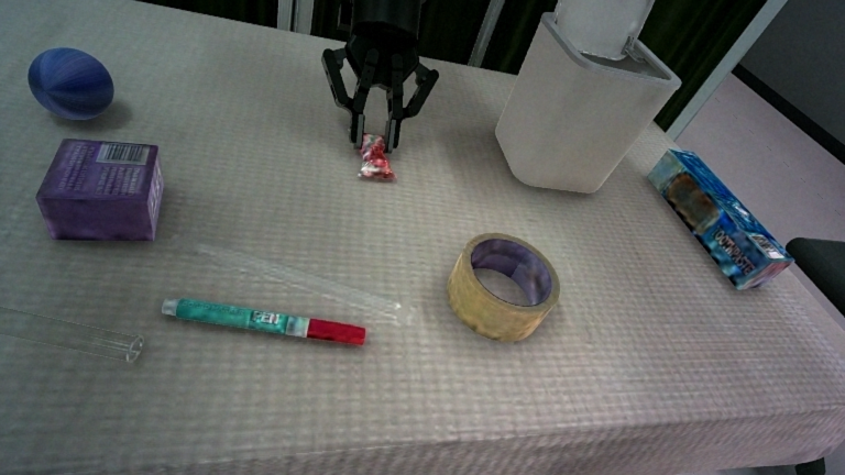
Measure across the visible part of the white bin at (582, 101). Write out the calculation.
Real span: about 16.4 cm
Edge pixels: (522, 64), (653, 118)
Apparent span = sqrt((653 - 522)^2 + (118 - 64)^2) = 142 px
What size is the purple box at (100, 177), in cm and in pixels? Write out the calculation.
Real span: about 8.2 cm
Edge pixels: (95, 240), (103, 140)
Apparent span = sqrt((103 - 95)^2 + (240 - 140)^2) = 100 px
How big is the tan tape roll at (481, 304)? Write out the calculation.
Real span: about 8.7 cm
Edge pixels: (455, 264), (548, 311)
Apparent span = sqrt((548 - 455)^2 + (311 - 264)^2) = 104 px
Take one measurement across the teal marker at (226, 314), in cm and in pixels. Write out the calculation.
Real span: about 10.2 cm
Edge pixels: (162, 305), (307, 327)
Apparent span = sqrt((307 - 162)^2 + (327 - 305)^2) = 147 px
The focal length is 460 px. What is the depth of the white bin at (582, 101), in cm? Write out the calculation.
Distance from the camera = focal length * real span / apparent span = 460 * 16.4 / 142 = 53.1 cm
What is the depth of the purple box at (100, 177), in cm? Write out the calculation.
Distance from the camera = focal length * real span / apparent span = 460 * 8.2 / 100 = 37.7 cm
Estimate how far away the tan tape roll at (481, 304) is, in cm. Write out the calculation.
Distance from the camera = focal length * real span / apparent span = 460 * 8.7 / 104 = 38.5 cm
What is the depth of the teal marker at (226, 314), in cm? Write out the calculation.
Distance from the camera = focal length * real span / apparent span = 460 * 10.2 / 147 = 31.9 cm
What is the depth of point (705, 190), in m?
0.603
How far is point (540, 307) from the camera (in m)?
0.387
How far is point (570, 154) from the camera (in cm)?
55.0
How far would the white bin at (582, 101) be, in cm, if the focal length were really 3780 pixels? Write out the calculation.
Distance from the camera = focal length * real span / apparent span = 3780 * 16.4 / 142 = 436.6 cm
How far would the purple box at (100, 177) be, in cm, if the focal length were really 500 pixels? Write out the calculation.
Distance from the camera = focal length * real span / apparent span = 500 * 8.2 / 100 = 41.0 cm
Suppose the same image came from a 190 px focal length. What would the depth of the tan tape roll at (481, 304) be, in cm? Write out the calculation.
Distance from the camera = focal length * real span / apparent span = 190 * 8.7 / 104 = 15.9 cm
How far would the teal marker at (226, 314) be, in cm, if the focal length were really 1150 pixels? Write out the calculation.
Distance from the camera = focal length * real span / apparent span = 1150 * 10.2 / 147 = 79.8 cm
